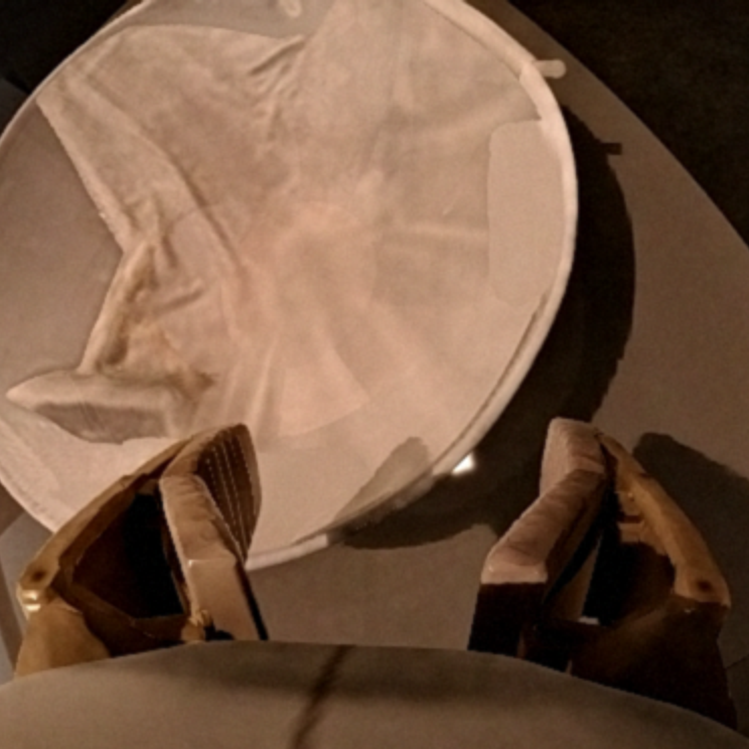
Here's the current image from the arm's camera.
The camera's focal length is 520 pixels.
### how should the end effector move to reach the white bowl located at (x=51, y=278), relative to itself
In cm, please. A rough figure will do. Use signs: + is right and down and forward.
[-21, -5, 12]

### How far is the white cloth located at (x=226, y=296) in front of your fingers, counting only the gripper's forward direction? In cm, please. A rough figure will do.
16

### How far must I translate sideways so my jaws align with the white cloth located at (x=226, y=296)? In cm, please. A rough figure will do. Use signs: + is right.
-11

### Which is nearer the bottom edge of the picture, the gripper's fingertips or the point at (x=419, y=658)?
the point at (x=419, y=658)

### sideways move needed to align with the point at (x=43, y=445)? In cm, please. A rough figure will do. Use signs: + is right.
-18

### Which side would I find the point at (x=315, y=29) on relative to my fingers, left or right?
left

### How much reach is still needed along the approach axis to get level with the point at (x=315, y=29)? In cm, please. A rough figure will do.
16

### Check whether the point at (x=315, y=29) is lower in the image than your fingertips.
no

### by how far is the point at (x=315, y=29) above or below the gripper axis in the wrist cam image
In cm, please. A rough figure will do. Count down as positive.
-18

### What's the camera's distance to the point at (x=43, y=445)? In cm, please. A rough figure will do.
21

